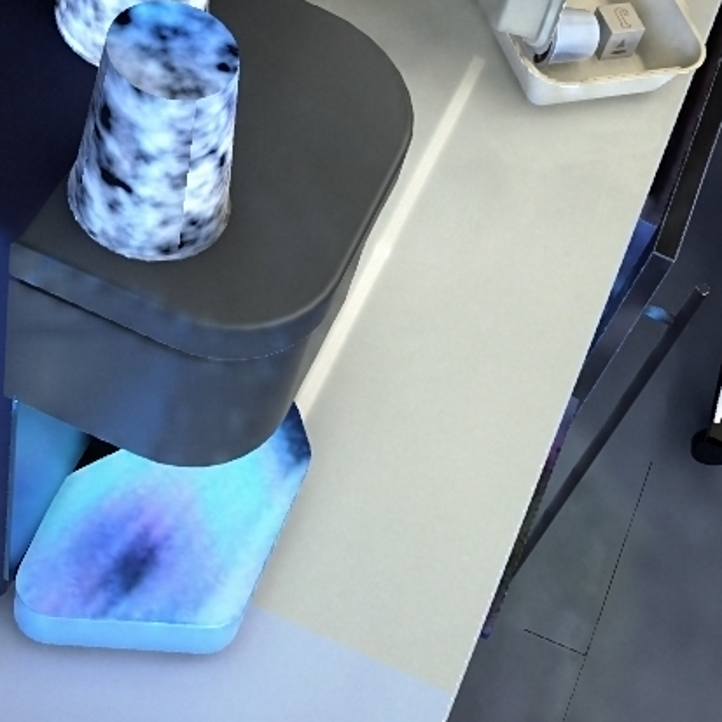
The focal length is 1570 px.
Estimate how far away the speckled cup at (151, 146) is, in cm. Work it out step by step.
True size ≈ 10.0 cm
Edge pixels: (145, 260), (161, 0)
Size in pixels = sqrt((161 - 145)^2 + (260 - 0)^2) = 260 px
Depth = focal length * true size / size in pixels = 1570 * 10.0 / 260 = 60.4 cm
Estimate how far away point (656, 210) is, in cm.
122.5
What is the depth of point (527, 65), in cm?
112.9
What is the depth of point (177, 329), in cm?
61.5
